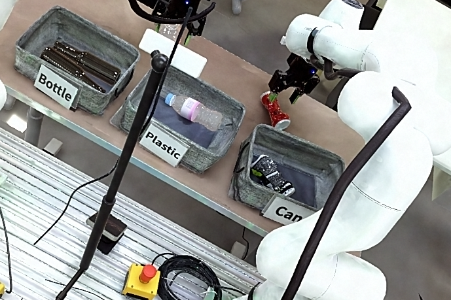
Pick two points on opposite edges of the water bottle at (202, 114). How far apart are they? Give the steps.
True size ≈ 15.7 cm
Endpoints: (170, 99), (221, 124)
Apparent size = √((221 - 170)² + (124 - 99)²) = 57 px
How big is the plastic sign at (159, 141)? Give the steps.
True size ≈ 11.6 cm
Endpoints: (144, 133), (183, 156)
Apparent size = √((183 - 144)² + (156 - 133)²) = 45 px
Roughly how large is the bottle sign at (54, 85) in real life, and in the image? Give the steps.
True size ≈ 12.4 cm
Endpoints: (37, 75), (78, 99)
Apparent size = √((78 - 37)² + (99 - 75)²) = 48 px
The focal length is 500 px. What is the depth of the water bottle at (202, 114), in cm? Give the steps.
Depth = focal length × true size / apparent size = 500 × 15.7 / 57 = 137.7 cm
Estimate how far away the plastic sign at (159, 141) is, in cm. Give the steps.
Depth = focal length × true size / apparent size = 500 × 11.6 / 45 = 128.9 cm
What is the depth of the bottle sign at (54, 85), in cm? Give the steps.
Depth = focal length × true size / apparent size = 500 × 12.4 / 48 = 129.2 cm
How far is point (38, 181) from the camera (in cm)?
134.1
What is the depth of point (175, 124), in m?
1.399
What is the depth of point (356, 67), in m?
1.010
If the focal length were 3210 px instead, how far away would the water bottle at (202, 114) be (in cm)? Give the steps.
Depth = focal length × true size / apparent size = 3210 × 15.7 / 57 = 884.2 cm
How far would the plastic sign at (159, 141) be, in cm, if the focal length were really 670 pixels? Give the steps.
Depth = focal length × true size / apparent size = 670 × 11.6 / 45 = 172.7 cm
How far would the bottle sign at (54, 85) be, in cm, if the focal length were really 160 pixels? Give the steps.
Depth = focal length × true size / apparent size = 160 × 12.4 / 48 = 41.3 cm
